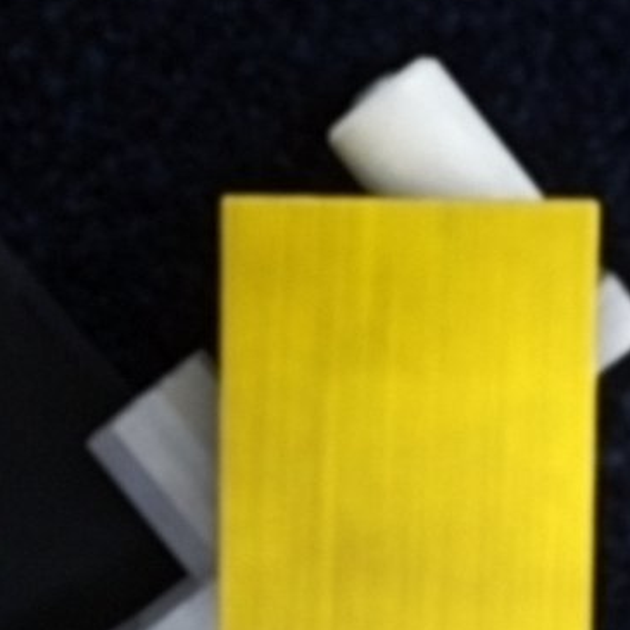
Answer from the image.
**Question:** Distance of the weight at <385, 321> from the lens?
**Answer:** 15.2cm

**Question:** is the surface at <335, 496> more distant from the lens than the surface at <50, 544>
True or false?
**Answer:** False

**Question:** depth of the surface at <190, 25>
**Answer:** 18.7cm

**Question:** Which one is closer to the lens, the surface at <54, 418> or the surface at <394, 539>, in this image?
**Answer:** The surface at <394, 539>

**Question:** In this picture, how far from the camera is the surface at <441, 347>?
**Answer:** 15.2cm

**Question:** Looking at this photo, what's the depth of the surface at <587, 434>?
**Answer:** 15.2cm

